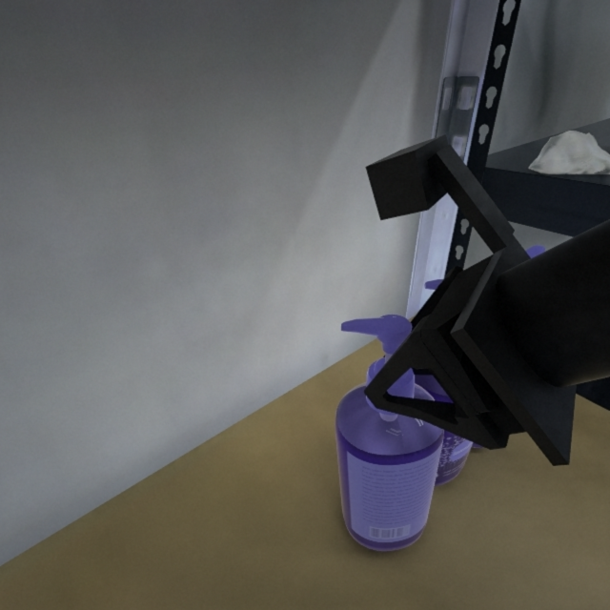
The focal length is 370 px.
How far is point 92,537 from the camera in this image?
1.038 feet

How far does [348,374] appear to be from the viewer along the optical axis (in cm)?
47.1

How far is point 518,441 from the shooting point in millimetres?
382

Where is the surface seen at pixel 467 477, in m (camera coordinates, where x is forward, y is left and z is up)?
(0.350, -0.155, -0.165)

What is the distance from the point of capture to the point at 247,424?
40.9cm

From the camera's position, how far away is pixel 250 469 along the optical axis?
1.195 feet

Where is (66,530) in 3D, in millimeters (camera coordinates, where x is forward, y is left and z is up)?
(322, 209, -197)

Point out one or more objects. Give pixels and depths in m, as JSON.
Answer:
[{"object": "white cloth", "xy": [577, 157], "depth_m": 0.396}, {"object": "purple pump bottle", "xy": [376, 498], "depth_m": 0.253}]

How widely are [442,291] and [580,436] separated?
31.2 centimetres

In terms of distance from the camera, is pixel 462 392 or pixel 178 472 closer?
pixel 462 392

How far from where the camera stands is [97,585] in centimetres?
28.6

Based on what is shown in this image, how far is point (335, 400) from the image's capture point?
0.434 m

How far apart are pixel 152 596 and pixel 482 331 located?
313mm

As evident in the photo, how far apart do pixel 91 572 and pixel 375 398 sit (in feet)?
0.897

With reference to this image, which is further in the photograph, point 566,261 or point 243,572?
point 243,572

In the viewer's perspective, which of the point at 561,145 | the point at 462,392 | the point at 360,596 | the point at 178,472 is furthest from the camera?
the point at 561,145

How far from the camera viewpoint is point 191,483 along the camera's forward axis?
0.354 m

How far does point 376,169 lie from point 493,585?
12.50 inches
